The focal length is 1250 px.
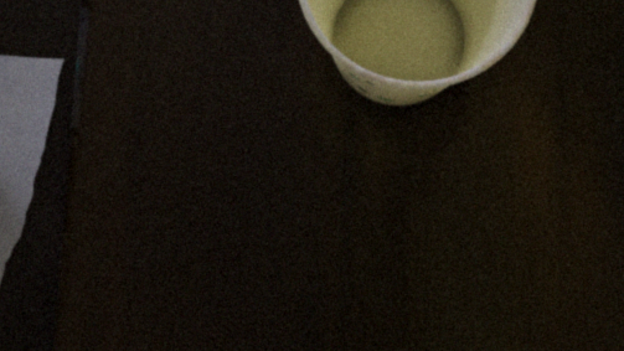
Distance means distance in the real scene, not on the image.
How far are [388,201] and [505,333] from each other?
3.00 inches

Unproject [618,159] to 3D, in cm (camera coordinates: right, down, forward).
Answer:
(13.7, -0.7, 56.8)

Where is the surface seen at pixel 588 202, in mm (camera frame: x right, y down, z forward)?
(123, 12, 566)

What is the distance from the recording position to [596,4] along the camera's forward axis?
57.9 centimetres

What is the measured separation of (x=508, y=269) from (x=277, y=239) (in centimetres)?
10.3

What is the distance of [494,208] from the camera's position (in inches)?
22.24

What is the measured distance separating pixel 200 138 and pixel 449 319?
13.8 centimetres

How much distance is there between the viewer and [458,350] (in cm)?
55.6

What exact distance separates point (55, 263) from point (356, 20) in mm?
335

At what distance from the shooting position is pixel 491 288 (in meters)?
0.560

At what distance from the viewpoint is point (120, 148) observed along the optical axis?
569 mm

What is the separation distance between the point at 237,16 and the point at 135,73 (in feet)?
0.178

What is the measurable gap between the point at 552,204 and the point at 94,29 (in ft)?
0.734

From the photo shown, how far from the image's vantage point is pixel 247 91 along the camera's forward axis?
22.55 inches

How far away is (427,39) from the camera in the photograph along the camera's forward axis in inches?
22.43

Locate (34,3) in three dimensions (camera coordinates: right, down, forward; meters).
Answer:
(-0.190, -0.118, 0.842)

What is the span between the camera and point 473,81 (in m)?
0.574

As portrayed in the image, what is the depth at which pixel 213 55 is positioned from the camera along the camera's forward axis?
57.5 cm
